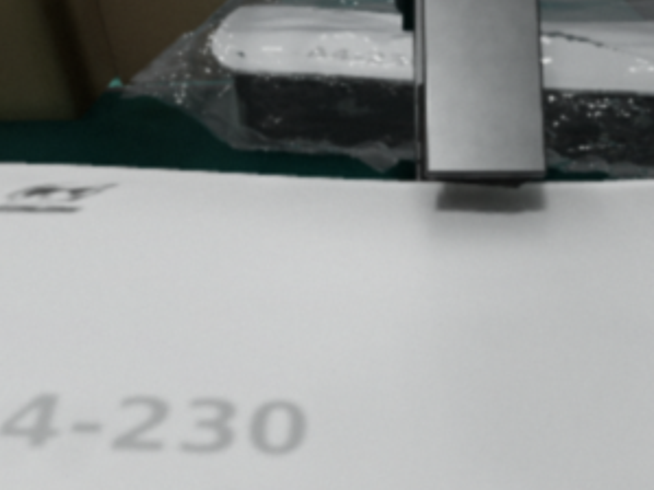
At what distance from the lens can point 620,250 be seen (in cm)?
15.4

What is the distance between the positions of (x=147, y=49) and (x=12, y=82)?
9.7cm

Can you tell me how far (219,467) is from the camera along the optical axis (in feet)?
0.433

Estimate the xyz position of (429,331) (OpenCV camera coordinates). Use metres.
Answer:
(0.024, 0.019, 0.144)

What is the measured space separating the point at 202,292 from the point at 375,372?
0.144 ft

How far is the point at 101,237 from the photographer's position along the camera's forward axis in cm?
16.5

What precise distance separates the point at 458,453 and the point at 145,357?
6.9 cm

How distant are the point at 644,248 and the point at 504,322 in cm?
4.3

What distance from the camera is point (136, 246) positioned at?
163 mm

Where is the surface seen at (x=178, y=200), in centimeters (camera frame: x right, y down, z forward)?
(-3.9, -1.3, 18.0)

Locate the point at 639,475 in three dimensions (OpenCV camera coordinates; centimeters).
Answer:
(6.2, 4.5, 12.4)

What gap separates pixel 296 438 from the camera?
0.134m

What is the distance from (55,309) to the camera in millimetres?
152

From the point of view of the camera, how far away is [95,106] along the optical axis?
0.505 metres

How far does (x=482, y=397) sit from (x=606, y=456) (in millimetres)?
27

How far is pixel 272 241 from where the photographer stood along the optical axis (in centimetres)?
16.3

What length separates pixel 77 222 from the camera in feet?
0.559
